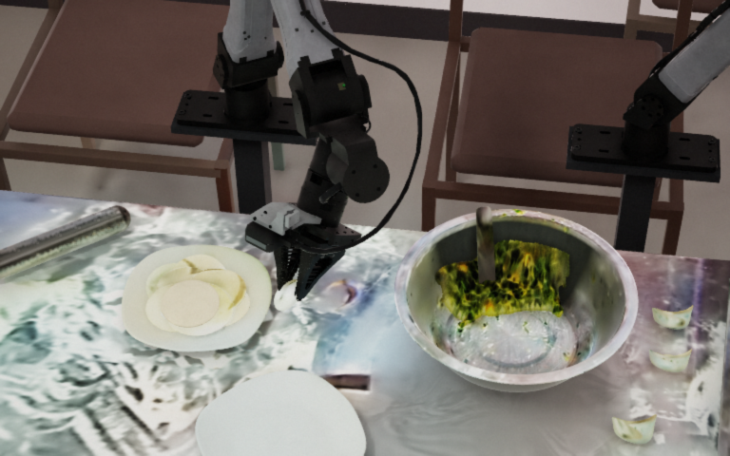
Operator: Quick one: depth of the spot at pixel 296,437? No need to be exact.
Robot: Its depth is about 179 centimeters.
Operator: Tell me how far it is between the white plate @ 137,295 and the spot at pixel 131,64. No need to be exact.
Robot: 76 centimeters or so.
Operator: From the camera's point of view, is the rolling pin @ 62,235 more than 100 centimeters away? True or false?
Robot: true
Operator: Which has the larger depth value, the large steel bowl @ 541,355 or the chair @ 529,142?
Robot: The chair is further.
Operator: Determine whether the white plate @ 137,295 is positioned farther from the camera than the spot at pixel 449,131. True or false?
Robot: false
Operator: Q: distance between the large steel bowl @ 541,355 and the rolling pin @ 62,235? No need to be exact.
Robot: Best guess: 64 centimeters.
Operator: How far from the spot at pixel 449,131 is the chair @ 529,142? No need to be exact.
Robot: Roughly 45 centimeters.
